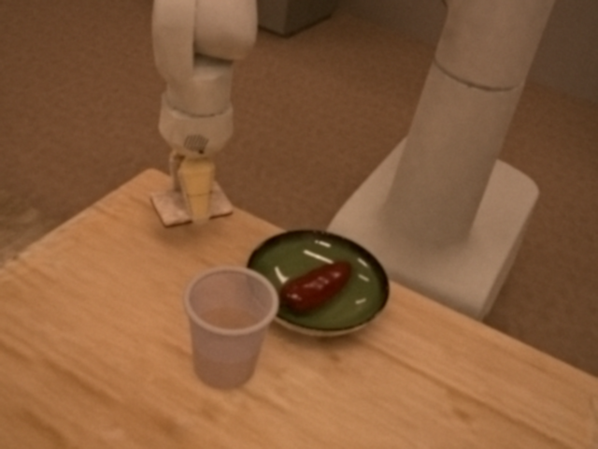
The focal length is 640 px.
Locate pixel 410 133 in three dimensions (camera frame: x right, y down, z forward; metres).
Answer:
(0.202, -0.165, 1.157)

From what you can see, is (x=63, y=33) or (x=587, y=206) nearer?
(x=587, y=206)

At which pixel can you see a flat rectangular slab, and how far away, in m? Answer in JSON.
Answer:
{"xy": [177, 213], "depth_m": 0.905}

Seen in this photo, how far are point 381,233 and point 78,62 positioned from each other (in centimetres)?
150.7

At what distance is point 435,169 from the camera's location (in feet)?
3.67

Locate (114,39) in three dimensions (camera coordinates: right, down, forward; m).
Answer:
(-0.711, -0.711, 2.463)

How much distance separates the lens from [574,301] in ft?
5.39

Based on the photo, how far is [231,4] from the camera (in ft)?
2.39

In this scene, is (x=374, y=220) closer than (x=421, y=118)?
No

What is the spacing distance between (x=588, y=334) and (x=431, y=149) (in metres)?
0.77

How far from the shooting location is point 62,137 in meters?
1.90

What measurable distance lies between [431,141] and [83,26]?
6.191 feet

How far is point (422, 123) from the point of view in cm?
110.6

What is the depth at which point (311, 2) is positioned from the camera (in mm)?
2692

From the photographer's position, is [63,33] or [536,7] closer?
[536,7]

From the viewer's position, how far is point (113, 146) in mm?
1901

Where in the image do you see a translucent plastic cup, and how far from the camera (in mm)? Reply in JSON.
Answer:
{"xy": [244, 301], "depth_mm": 779}

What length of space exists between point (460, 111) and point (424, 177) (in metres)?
0.15

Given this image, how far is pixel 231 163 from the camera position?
1.92 metres

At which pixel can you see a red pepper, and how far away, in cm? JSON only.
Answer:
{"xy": [306, 284], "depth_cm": 86.6}
